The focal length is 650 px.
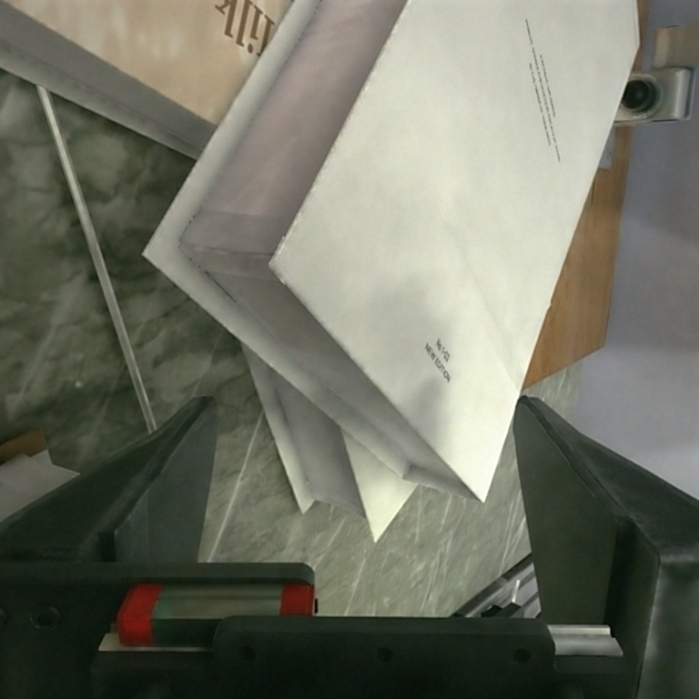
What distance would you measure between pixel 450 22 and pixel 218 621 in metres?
0.165

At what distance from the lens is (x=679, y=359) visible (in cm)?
67.1

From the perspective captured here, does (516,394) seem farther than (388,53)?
Yes

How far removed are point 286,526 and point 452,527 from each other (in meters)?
0.193

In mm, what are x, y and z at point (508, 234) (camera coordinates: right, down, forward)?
(60, -44, 245)

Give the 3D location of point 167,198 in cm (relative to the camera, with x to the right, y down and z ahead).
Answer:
(-6.4, -5.3, 22.6)

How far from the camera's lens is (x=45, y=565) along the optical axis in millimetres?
107

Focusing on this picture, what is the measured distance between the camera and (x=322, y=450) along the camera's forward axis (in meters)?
0.282

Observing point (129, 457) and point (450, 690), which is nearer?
point (450, 690)

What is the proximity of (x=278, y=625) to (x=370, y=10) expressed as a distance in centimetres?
16.2

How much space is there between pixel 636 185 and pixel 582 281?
19.3 centimetres

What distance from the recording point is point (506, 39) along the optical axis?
0.704 ft

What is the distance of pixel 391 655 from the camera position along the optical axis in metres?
0.094

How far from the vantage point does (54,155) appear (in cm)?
19.2

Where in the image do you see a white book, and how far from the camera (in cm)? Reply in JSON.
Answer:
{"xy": [415, 159], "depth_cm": 17.9}

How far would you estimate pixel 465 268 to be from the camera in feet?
0.717

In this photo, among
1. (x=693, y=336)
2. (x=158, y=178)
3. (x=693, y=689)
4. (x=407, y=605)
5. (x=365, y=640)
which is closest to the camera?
(x=365, y=640)

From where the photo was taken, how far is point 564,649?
0.323ft
